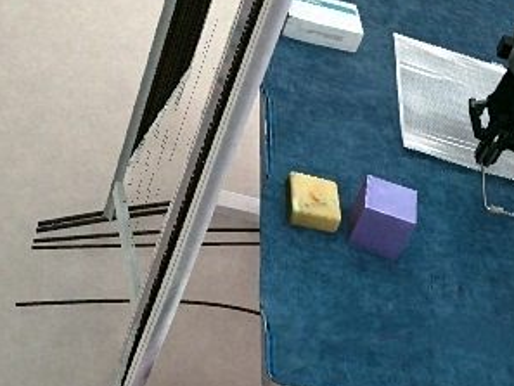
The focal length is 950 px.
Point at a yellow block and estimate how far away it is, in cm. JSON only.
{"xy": [301, 198], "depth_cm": 127.2}
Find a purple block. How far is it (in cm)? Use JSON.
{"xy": [381, 225], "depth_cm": 124.7}
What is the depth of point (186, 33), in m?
2.221
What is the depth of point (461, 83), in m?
1.694
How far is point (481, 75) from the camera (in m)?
1.744
